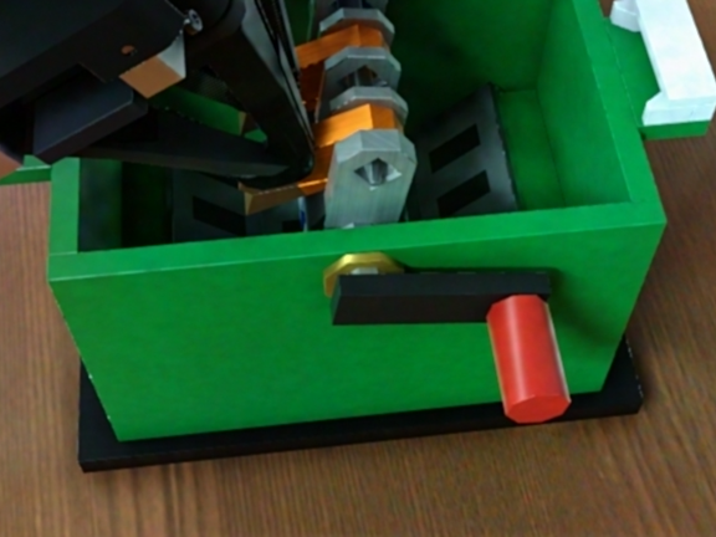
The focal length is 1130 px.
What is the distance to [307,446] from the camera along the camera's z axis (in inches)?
15.55

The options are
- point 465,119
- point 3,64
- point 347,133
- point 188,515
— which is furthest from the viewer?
point 465,119

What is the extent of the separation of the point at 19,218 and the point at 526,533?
0.231 metres

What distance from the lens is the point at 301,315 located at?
0.330 m

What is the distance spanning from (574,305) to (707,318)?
4.16 inches

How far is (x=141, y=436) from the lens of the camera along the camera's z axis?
1.271ft

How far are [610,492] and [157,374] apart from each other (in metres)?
0.160

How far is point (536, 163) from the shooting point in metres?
0.400

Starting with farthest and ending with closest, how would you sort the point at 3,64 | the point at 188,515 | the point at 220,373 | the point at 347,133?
the point at 188,515 > the point at 220,373 > the point at 347,133 > the point at 3,64

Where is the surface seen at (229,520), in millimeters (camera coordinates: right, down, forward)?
(-43, 85, 384)

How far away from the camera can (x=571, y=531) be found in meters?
0.381

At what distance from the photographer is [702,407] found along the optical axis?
0.406 metres

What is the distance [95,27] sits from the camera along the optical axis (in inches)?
7.76

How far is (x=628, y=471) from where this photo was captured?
1.288ft

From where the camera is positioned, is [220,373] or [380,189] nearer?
[380,189]

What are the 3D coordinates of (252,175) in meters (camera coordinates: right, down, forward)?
(-0.027, -0.024, 0.296)

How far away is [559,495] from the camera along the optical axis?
1.274 ft

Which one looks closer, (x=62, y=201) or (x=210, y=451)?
(x=62, y=201)

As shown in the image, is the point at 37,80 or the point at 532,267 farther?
the point at 532,267

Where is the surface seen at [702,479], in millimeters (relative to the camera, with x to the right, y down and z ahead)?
(120, 73, 391)

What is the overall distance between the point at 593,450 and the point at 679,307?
7.0 centimetres

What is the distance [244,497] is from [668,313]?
0.172 meters

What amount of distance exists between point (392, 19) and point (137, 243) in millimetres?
114
